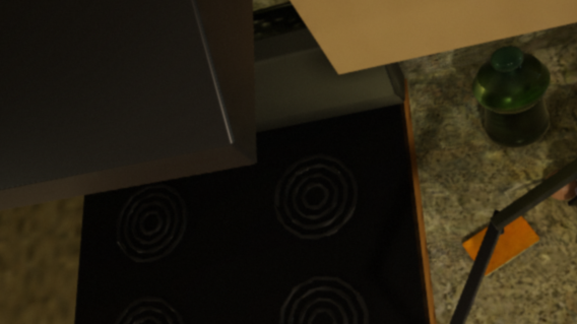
Query: What's the as-the-crow-flies distance from the spot at (x=24, y=233) to the spot at (x=401, y=318), in meters?
Result: ~0.93 metres.
Query: How far from the camera would you say the spot at (x=261, y=158) is, in meters?
Result: ~1.40 metres.
Query: i need the depth for the spot at (x=401, y=318)
(Unit: meters)
Result: ~1.18 metres.
Query: Based on this photo, what's the distance between the spot at (x=193, y=187) and the spot at (x=261, y=158), in meters?
Result: ~0.17 metres.
Query: Tell me the distance from the viewpoint to the spot at (x=24, y=233). (Unit: meters)
Result: ~1.58 metres.
Query: Please tell me the depth of the spot at (x=193, y=187) as seen from the camera. (Unit: meters)
Result: ~1.44 metres.
Query: Does the spot at (x=85, y=252) fall at a range of less than 1.9 metres from the camera? (Y/N)
Result: Y.
Query: How far back from the lens is the spot at (x=511, y=119), in meters?
Result: ~1.12 metres.
